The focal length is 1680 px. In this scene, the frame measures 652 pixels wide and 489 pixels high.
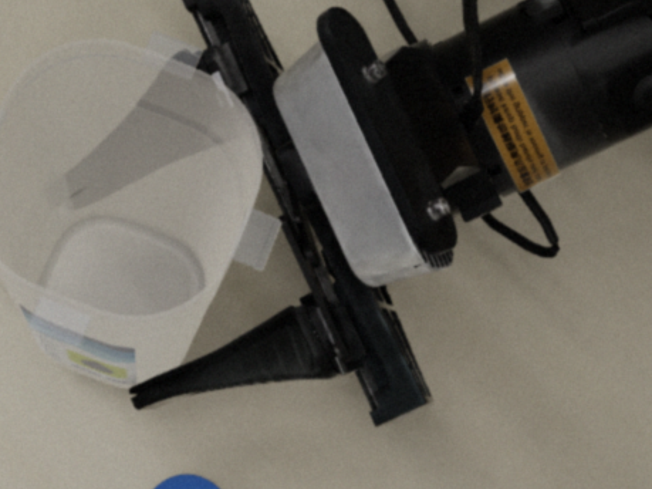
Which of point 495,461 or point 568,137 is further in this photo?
point 495,461

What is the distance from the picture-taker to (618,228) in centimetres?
67.8

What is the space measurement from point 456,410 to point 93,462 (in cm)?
14.1

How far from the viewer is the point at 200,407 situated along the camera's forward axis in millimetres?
641

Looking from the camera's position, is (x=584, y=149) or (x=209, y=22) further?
(x=209, y=22)

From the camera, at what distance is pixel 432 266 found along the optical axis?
48.9cm

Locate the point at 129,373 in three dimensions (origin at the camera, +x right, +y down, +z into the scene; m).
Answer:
(-0.064, 0.042, 0.550)

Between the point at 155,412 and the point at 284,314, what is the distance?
0.361 feet

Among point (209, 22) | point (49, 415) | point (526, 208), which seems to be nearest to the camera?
point (209, 22)

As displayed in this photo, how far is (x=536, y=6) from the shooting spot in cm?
54.4

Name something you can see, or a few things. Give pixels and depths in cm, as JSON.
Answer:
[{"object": "clear container", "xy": [127, 255], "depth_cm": 61.2}]

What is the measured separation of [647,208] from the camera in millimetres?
681

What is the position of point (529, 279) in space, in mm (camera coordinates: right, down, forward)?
(80, 14, 669)

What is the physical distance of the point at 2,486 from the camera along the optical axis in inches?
24.62

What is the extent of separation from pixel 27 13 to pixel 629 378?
27.9 cm

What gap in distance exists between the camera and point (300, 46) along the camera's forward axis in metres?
0.680

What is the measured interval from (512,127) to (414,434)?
0.512 feet

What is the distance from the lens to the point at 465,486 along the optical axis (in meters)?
0.646
